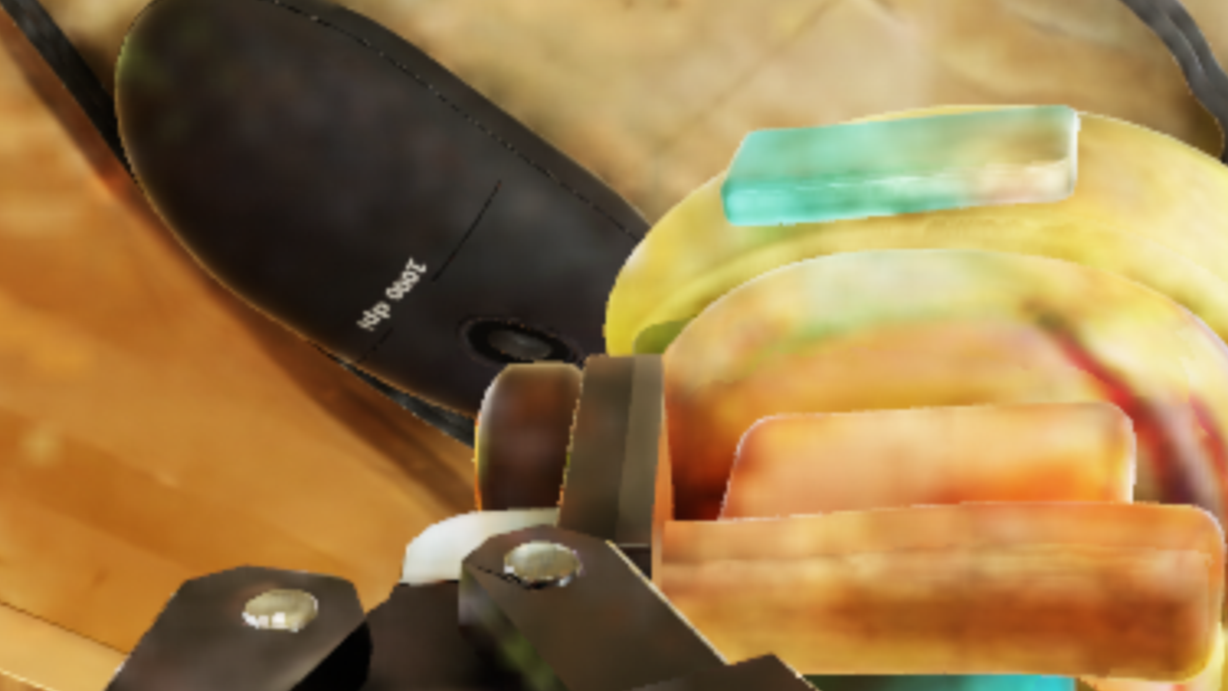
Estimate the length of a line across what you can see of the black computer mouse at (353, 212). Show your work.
True span ≈ 5.6 cm
Opposite edges: (280, 323), (450, 69)
Apparent span = √((450 − 280)² + (323 − 69)²) = 306 px
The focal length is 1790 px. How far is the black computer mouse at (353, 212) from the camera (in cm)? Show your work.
Distance = focal length × true span / apparent span = 1790 × 5.6 / 306 = 32.8 cm
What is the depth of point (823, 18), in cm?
30.6
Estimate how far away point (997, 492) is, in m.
0.143
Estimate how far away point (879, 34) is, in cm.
30.7
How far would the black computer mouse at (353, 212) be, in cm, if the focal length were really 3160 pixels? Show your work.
Distance = focal length × true span / apparent span = 3160 × 5.6 / 306 = 57.8 cm
